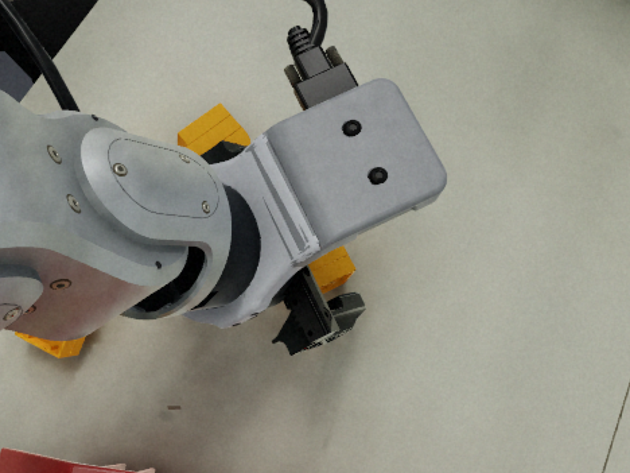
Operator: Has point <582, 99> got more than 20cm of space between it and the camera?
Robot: Yes.
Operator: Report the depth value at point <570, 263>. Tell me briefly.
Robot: 38.9cm or so.
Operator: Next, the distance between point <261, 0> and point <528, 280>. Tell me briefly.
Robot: ~24.7cm
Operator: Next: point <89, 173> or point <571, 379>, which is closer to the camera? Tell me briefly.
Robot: Closer: point <89, 173>
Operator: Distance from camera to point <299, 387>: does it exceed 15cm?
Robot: Yes.
